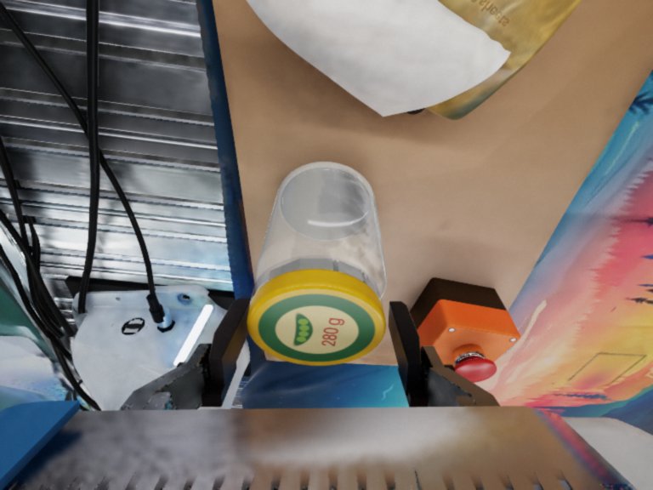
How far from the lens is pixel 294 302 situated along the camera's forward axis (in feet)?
0.49

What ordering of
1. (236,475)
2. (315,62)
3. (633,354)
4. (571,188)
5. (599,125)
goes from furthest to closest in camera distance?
(633,354)
(571,188)
(599,125)
(315,62)
(236,475)

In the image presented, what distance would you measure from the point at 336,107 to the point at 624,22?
0.601 feet

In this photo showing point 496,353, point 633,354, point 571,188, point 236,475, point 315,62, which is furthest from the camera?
point 633,354

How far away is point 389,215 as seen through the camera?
29.1 centimetres

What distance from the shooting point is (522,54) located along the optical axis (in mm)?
164

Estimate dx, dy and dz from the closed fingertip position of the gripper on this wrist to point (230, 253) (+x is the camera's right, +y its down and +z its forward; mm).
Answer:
(-94, -30, 147)

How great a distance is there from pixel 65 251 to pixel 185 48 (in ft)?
0.88

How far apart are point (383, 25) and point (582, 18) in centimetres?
14.4

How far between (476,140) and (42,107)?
1.102 ft

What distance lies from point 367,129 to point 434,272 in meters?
0.17

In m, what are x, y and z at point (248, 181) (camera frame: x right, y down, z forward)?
(-0.066, -0.054, 0.274)

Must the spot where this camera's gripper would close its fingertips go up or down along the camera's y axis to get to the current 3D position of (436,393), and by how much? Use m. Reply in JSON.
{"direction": "down", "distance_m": 0.019}

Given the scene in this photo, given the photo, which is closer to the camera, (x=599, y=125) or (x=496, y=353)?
(x=599, y=125)

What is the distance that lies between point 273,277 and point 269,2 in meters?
0.13

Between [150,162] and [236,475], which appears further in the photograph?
[150,162]

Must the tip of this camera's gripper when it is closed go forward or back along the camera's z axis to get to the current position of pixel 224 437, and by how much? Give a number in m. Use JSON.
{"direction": "back", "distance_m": 0.148}

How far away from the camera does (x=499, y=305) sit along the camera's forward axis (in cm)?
32.9

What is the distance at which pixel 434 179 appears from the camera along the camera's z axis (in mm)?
267

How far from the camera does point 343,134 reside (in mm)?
244

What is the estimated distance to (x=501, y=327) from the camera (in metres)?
0.30

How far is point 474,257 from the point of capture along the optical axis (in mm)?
323

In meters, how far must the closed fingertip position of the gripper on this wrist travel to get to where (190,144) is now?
0.18

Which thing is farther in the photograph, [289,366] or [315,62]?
[289,366]

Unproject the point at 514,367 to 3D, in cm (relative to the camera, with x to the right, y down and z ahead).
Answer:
(27.0, 17.6, 46.3)

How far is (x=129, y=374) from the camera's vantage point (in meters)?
0.32

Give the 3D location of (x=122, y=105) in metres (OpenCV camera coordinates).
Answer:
(-0.163, -0.112, 0.259)
